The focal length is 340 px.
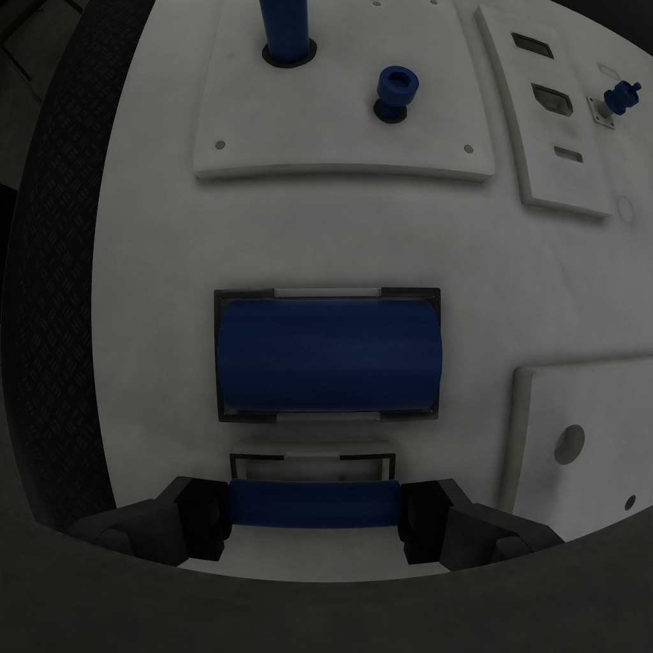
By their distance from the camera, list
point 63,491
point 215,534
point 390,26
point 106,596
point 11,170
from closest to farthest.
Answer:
point 106,596 → point 215,534 → point 390,26 → point 63,491 → point 11,170

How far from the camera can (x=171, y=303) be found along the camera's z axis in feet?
0.374

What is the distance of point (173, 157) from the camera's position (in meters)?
0.112

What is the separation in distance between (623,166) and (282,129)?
0.172 m

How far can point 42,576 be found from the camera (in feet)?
0.082

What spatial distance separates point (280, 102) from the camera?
0.103 meters

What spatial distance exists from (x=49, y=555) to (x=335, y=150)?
0.128m

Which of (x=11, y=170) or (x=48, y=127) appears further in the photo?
(x=11, y=170)

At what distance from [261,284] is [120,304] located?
0.058m

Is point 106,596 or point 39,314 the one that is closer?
point 106,596

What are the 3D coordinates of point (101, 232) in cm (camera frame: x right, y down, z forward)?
(-9.2, -3.8, 11.3)

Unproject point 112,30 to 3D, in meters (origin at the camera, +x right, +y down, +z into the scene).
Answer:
(-0.127, -0.176, 0.116)

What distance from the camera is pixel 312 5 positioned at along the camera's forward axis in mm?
102

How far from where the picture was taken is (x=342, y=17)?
102mm

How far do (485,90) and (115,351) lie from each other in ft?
0.626

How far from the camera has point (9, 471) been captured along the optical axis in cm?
87.0

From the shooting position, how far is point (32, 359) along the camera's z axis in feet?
0.397
